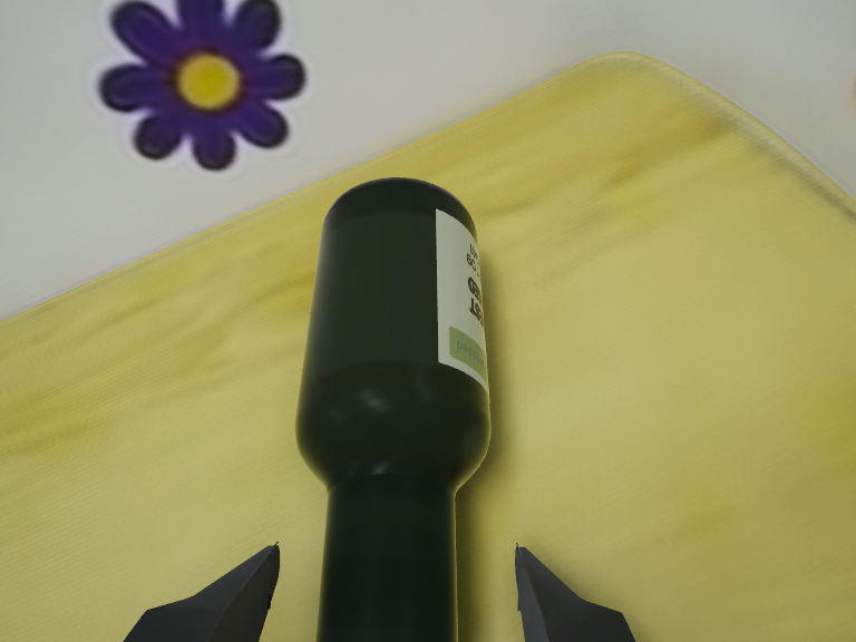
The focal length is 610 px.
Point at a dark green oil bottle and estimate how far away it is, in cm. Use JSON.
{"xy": [386, 441], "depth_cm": 12.6}
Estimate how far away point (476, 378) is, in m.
0.14
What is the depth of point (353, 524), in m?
0.12
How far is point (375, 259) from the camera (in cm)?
14.9
